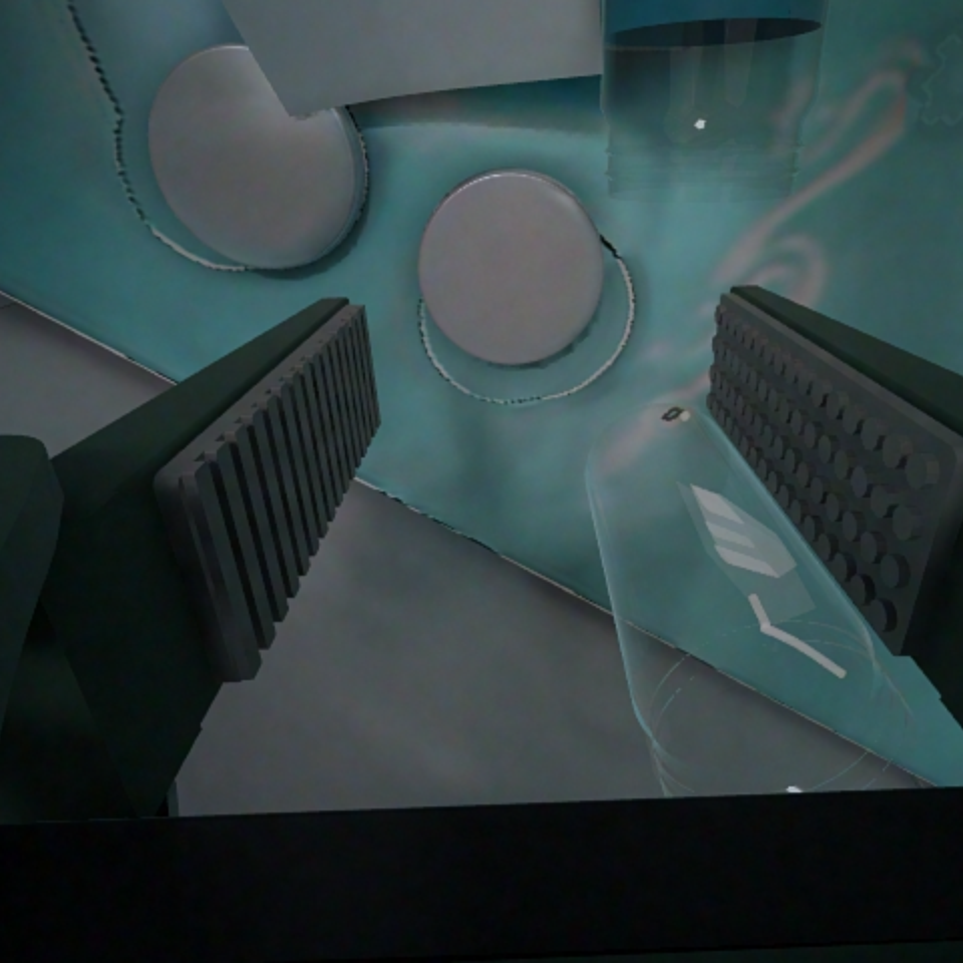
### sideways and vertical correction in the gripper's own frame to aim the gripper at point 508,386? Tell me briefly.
Go 0.007 m left and 0.033 m down.

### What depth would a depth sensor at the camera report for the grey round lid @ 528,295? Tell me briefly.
I'd estimate 0.184 m.

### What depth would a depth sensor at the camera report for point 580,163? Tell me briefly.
I'd estimate 0.178 m.

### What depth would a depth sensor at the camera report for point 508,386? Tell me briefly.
I'd estimate 0.206 m.

